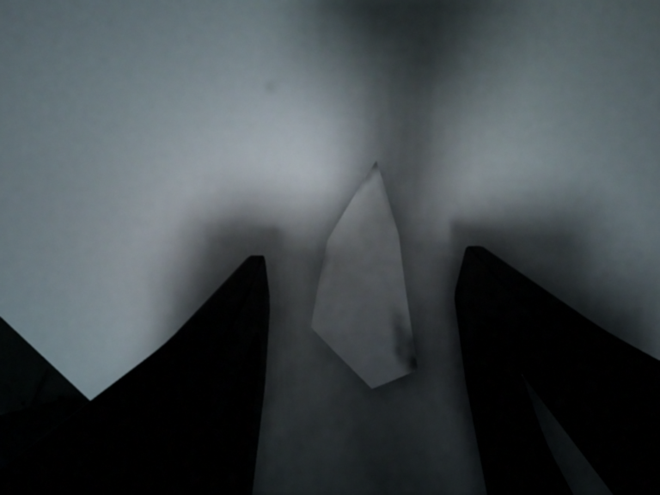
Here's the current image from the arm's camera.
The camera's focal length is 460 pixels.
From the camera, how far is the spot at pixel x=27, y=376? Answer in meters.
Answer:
Roughly 0.638 meters from the viewpoint.
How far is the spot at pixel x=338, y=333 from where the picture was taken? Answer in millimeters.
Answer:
Maybe 101 millimeters.
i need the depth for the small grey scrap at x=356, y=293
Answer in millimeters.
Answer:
Roughly 101 millimeters.
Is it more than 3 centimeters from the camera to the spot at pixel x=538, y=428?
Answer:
Yep.
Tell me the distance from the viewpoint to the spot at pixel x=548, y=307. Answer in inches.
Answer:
Looks like 2.4 inches.
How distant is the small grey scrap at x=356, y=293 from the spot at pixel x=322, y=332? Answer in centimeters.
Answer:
Somewhere around 1.1 centimeters.
